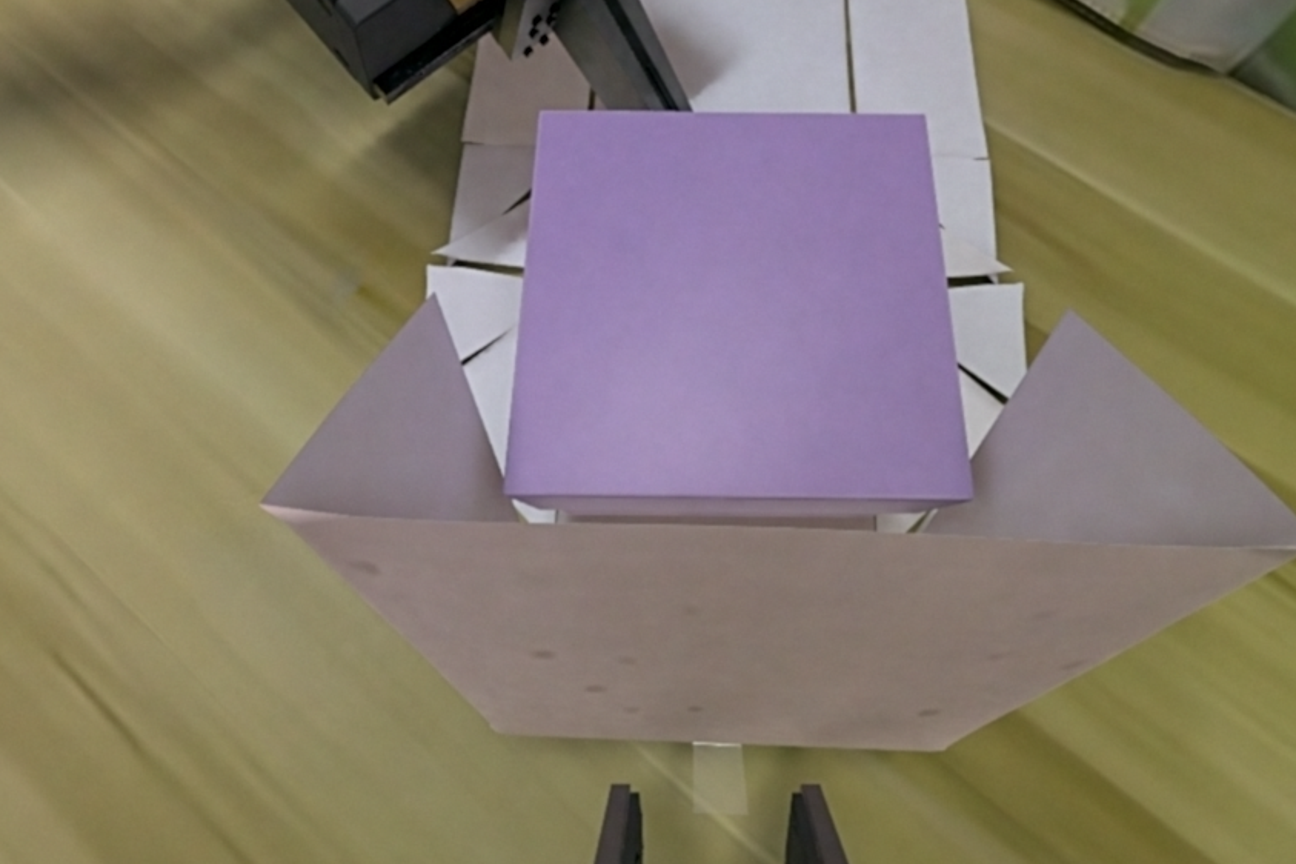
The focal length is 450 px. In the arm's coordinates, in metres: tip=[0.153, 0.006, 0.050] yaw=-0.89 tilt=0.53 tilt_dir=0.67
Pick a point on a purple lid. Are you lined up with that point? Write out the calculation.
Purple lid: at (712, 283)
Going straight down, the gripper lands at: (709, 793)
Offset right in the picture ≈ 0.002 m
Offset up in the picture ≈ 0.131 m
Picture right, in the arm's axes = (cos(yaw), sin(yaw)) = (cos(-0.89), sin(-0.89)) = (0.629, -0.777)
Picture up, in the arm's axes = (-sin(yaw), cos(yaw)) = (0.777, 0.629)
Move = offset right · picture right + offset up · picture up = 0.002 · (0.629, -0.777) + 0.131 · (0.777, 0.629) = (0.103, 0.081) m
Target = tip + move = (0.153, 0.006) + (0.103, 0.081) = (0.256, 0.087) m
Distance to move = √(0.103² + 0.081²) = 0.131 m
Lined up (within 0.02 m)? 0.131 ≥ 0.02, so no
